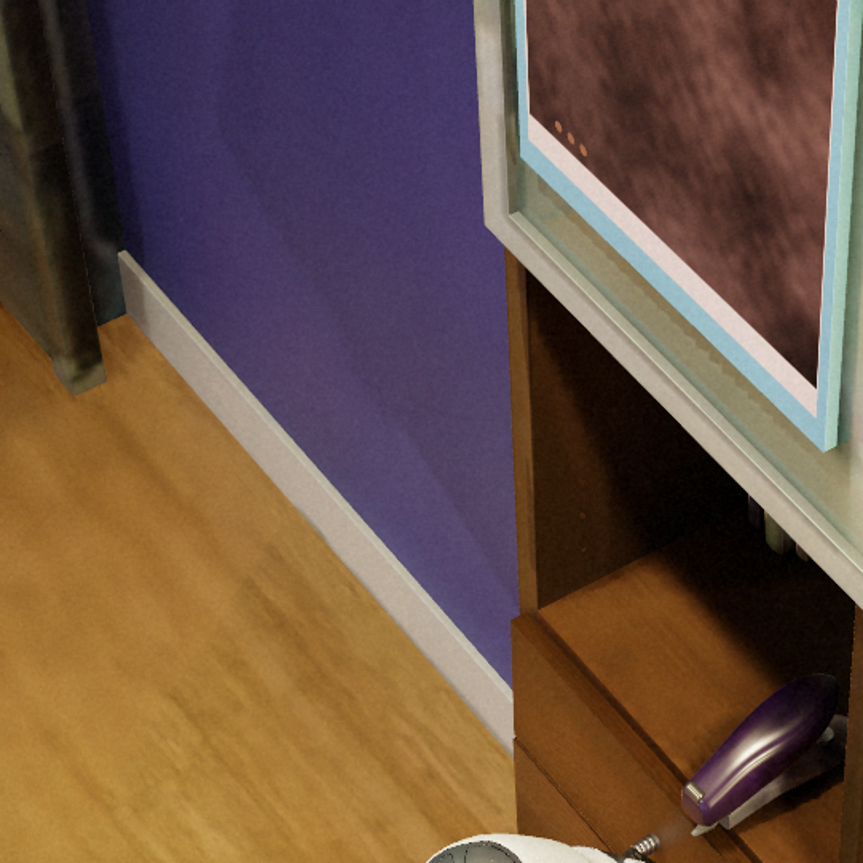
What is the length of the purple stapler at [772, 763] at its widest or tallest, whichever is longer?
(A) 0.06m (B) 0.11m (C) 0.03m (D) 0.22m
B
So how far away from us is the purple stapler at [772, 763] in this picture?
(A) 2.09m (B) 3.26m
A
